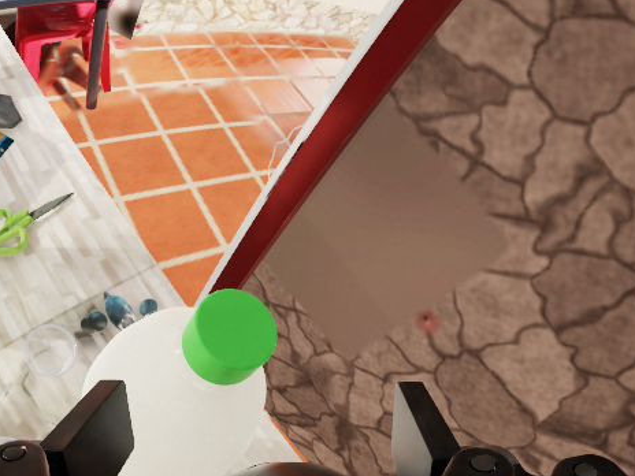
the spot at (227, 379) approach depth from fingertips: 0.029 m
fingertips → the spot at (236, 350): 0.029 m
